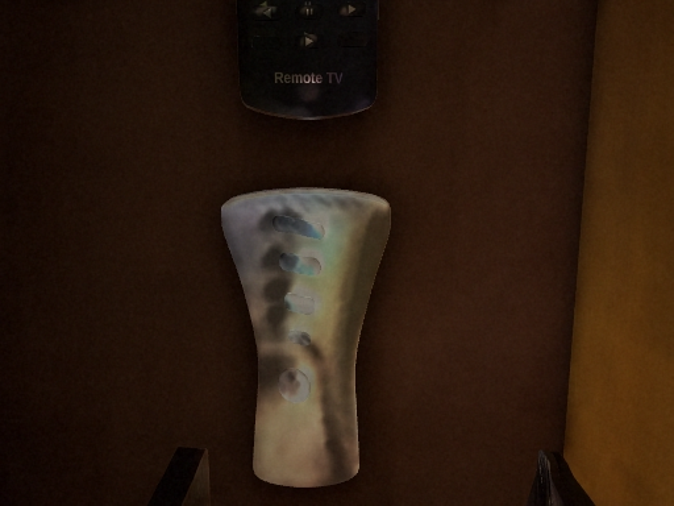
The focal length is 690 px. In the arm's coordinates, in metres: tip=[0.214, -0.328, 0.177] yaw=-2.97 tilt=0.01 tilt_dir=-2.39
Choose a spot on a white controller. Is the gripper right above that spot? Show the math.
White controller: pixel (319, 232)
Going straight down, the gripper lands at: (351, 347)
Offset right in the picture ≈ -0.012 m
Offset up in the picture ≈ 0.046 m
Picture right, in the arm's axes = (cos(yaw), sin(yaw)) = (cos(-2.97), sin(-2.97)) = (-0.985, -0.171)
Picture up, in the arm's axes = (-sin(yaw), cos(yaw)) = (0.171, -0.985)
Move = offset right × picture right + offset up × picture up = -0.012 × (-0.985, -0.171) + 0.046 × (0.171, -0.985) = (0.020, -0.043) m
Target = tip + move = (0.214, -0.328) + (0.020, -0.043) = (0.234, -0.371) m
Distance to move = √(0.020² + (-0.043)²) = 0.047 m
Lined up (within 0.02 m)? 0.047 ≥ 0.02, so no
